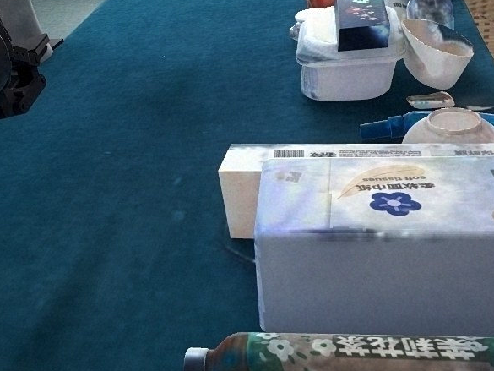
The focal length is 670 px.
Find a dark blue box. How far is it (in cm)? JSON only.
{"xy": [356, 8], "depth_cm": 84.7}
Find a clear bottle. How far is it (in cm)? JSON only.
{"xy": [435, 5], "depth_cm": 87.7}
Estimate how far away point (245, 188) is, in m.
0.599
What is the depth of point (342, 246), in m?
0.457
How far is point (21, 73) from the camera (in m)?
0.600
